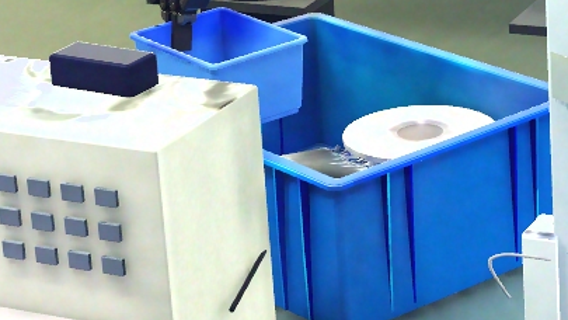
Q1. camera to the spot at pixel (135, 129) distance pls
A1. 2.10 m

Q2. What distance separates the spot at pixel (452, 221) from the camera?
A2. 2.43 m

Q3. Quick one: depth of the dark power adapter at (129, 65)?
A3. 2.17 m

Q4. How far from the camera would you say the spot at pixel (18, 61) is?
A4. 2.30 m

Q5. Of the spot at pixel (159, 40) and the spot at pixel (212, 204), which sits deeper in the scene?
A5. The spot at pixel (159, 40)

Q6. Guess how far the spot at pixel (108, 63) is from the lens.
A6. 2.18 m

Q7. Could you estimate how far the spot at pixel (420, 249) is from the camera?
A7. 2.41 m

